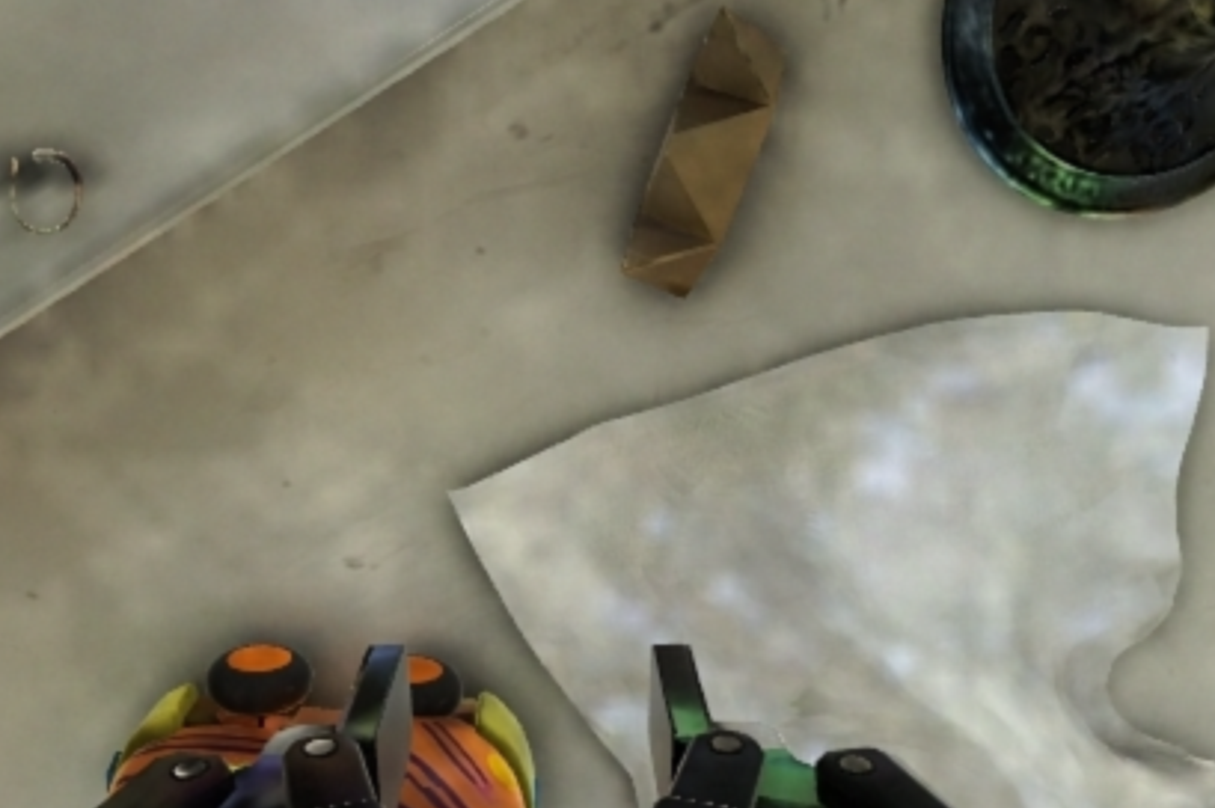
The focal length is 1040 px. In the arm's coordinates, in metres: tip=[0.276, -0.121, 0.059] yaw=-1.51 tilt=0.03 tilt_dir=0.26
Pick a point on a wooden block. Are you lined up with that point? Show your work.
Wooden block: at (729, 132)
Going straight down, the gripper lands at: (539, 550)
Error right in the image ≈ 0.046 m
Error up in the image ≈ 0.108 m
Image right, in the arm's axes = (cos(yaw), sin(yaw)) = (cos(-1.51), sin(-1.51)) = (0.061, -0.998)
Image up, in the arm's axes = (-sin(yaw), cos(yaw)) = (0.998, 0.061)
Move = error right · image right + error up · image up = 0.046 · (0.061, -0.998) + 0.108 · (0.998, 0.061) = (0.111, -0.039) m
New position = tip + move = (0.276, -0.121) + (0.111, -0.039) = (0.387, -0.160) m
Length of the move = √(0.111² + (-0.039)²) = 0.118 m
Lined up (within 0.02 m)? 0.118 ≥ 0.02, so no
